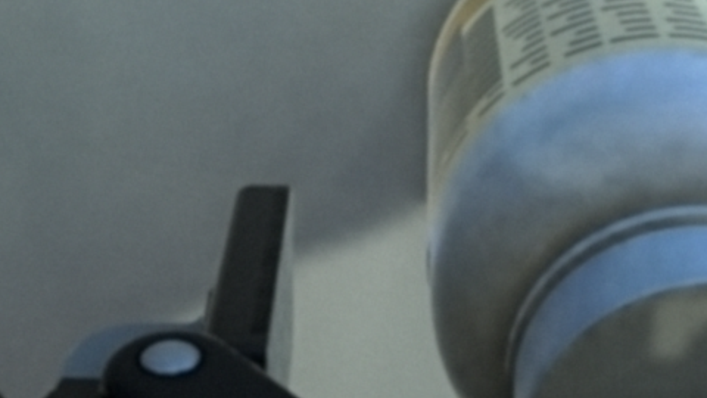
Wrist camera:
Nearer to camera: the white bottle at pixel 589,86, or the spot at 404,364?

The white bottle at pixel 589,86

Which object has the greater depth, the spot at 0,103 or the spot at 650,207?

The spot at 0,103

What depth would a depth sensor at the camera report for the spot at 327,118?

9.1in

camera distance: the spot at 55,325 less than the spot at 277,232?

Nope

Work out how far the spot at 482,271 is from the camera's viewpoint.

5.8in

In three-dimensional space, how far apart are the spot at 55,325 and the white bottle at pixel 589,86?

5.2in

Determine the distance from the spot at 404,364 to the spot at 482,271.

4.1in

